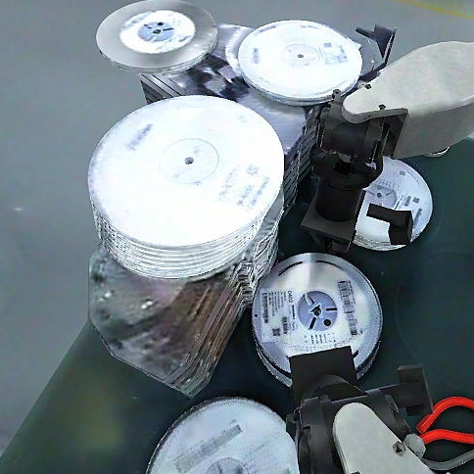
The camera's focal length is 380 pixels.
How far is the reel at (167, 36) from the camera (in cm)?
55.4
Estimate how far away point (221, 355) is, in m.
0.508
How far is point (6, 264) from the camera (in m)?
1.298
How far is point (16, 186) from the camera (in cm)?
147.4
